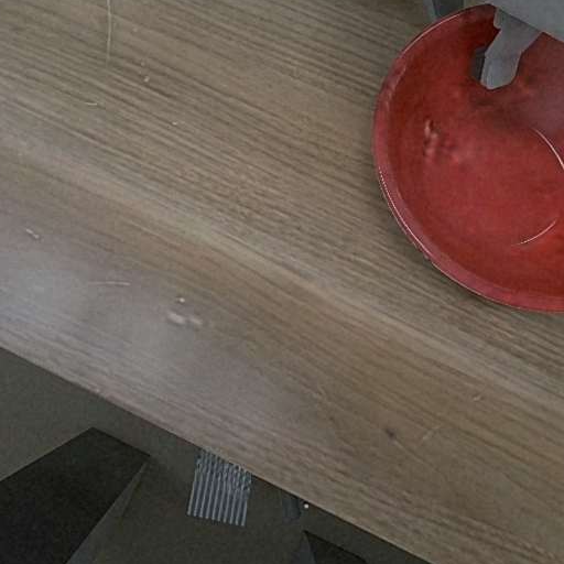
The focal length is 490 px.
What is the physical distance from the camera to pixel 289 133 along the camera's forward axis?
0.289m

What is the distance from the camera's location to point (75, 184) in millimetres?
275

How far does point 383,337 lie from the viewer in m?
0.280

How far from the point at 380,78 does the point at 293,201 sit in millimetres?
97

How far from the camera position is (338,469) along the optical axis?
27.0cm

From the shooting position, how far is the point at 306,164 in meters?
0.288

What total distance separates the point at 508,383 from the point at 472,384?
0.020m

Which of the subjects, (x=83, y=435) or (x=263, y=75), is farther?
(x=83, y=435)

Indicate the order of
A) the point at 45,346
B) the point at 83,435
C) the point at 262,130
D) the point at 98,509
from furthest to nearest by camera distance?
the point at 83,435
the point at 98,509
the point at 262,130
the point at 45,346

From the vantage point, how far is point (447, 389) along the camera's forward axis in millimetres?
280

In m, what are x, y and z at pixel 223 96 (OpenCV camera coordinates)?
(-0.036, -0.113, 0.288)

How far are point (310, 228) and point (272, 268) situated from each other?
32 mm

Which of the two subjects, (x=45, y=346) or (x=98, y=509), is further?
(x=98, y=509)

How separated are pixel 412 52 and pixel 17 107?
22.6 centimetres

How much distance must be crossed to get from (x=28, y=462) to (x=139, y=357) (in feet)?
3.230

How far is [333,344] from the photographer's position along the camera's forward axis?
277 mm

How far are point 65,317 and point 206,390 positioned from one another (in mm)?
86

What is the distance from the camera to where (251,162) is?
0.285 m

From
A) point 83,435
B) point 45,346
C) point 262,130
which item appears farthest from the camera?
point 83,435

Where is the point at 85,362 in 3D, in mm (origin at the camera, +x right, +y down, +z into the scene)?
(-105, 42, 265)

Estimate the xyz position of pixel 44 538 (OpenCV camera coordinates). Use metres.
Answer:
(-0.277, 0.295, 0.596)

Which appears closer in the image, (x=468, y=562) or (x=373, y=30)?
(x=468, y=562)

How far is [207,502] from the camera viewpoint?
751 millimetres
